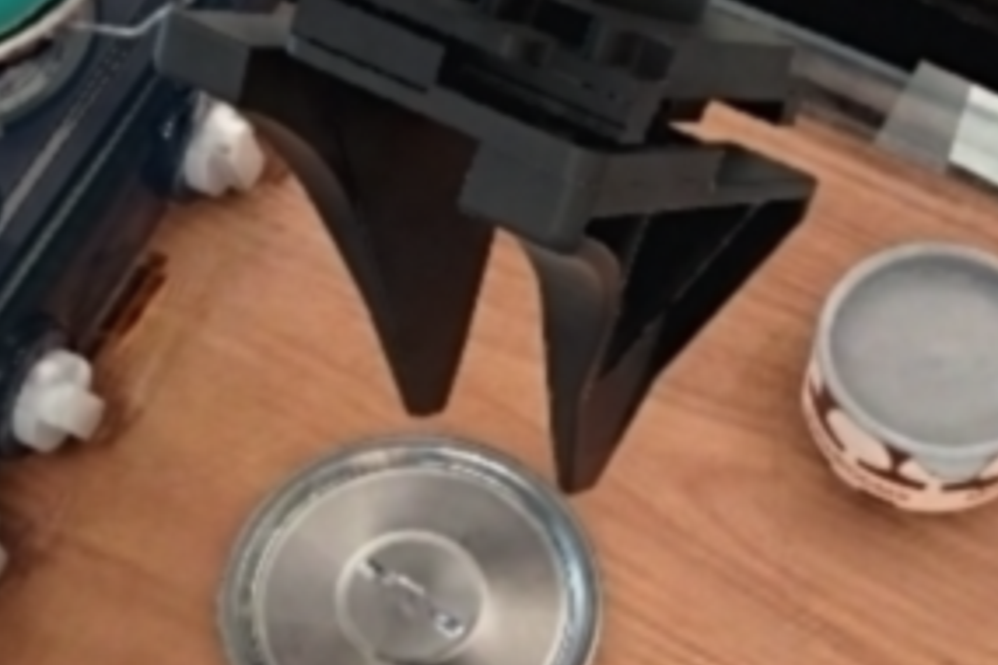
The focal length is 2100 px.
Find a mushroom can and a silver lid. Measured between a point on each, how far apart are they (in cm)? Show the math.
Mushroom can: at (877, 467), depth ≈ 55.0 cm
Silver lid: at (484, 610), depth ≈ 54.6 cm
Offset in the image plane ≈ 10.9 cm
Depth offset = 55.0 - 54.6 = 0.4 cm
Distance = sqrt(offset in the image plane^2 + depth offset^2) = sqrt(10.9^2 + 0.4^2) = 10.9 cm
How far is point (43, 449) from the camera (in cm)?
56.1
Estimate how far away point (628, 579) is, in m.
0.555
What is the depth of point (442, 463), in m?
0.569
